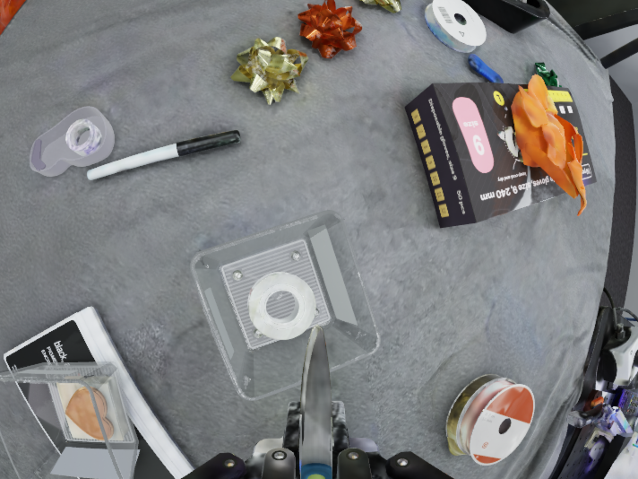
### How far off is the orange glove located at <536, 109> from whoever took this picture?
~25.3 centimetres

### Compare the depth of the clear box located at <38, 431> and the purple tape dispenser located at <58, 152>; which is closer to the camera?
the clear box

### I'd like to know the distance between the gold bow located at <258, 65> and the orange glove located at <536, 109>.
~26.6 centimetres

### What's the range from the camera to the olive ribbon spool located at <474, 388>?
~30.6 centimetres

